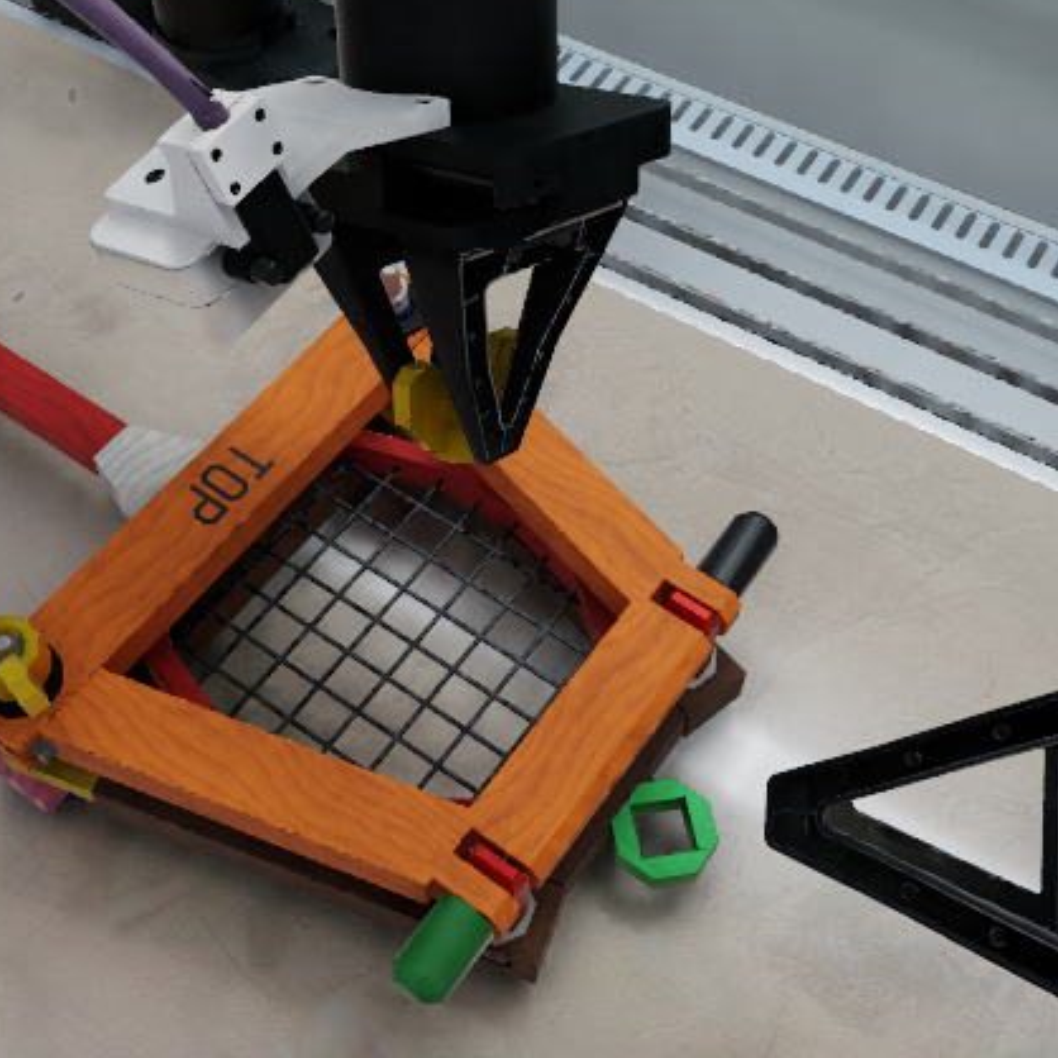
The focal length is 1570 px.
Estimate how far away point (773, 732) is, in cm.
53.0
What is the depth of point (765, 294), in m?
0.649
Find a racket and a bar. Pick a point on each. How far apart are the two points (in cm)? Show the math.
Racket: at (474, 494), depth ≈ 55.0 cm
Bar: at (241, 474), depth ≈ 52.5 cm
Difference in the image plane ≈ 7.8 cm
Depth difference = 55.0 − 52.5 = 2.5 cm
Distance = √(difference in the image plane² + depth difference²) = √(7.8² + 2.5²) = 8.2 cm
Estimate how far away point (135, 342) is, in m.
0.639
